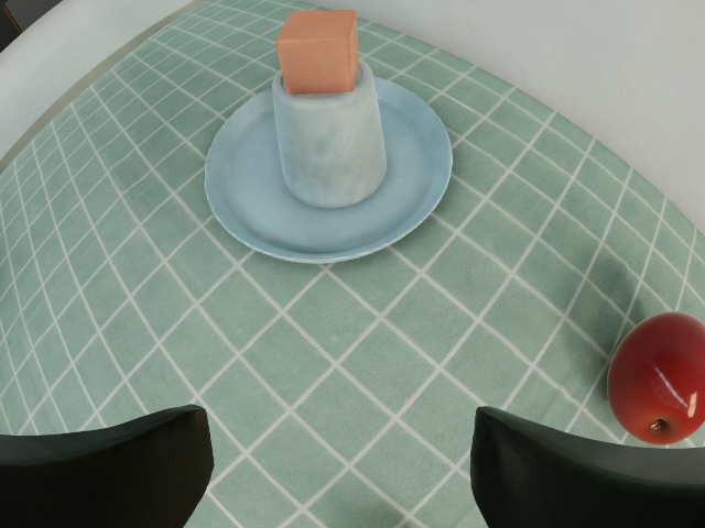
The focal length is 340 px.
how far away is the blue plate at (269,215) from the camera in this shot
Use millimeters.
~232 mm
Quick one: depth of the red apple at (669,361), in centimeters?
~11.8 cm
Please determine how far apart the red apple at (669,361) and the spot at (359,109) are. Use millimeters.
~212 mm
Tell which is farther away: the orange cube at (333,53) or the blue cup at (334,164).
the blue cup
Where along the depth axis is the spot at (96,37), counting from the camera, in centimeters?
~44.6 cm
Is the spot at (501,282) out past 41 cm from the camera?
no
